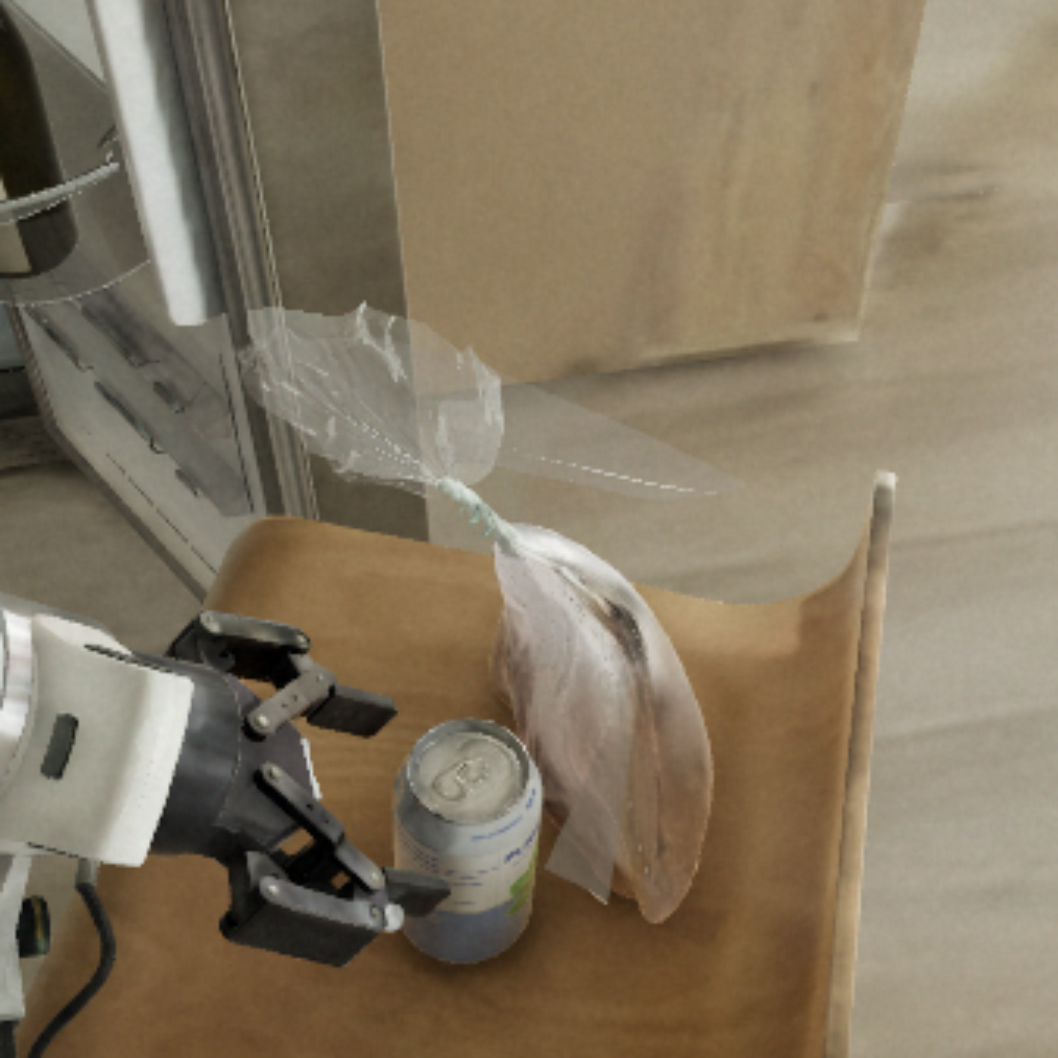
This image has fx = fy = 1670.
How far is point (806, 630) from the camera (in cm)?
90.8
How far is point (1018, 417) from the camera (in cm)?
186.8
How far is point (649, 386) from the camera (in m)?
1.879
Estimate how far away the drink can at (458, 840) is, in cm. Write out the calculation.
Real span ~ 6.3 cm
Opposite edges: (395, 840), (538, 840)
Span in the image = 538 - 395 = 143 px
Distance from the camera = focal length * real span / span in the image = 1670 * 6.3 / 143 = 73.6 cm
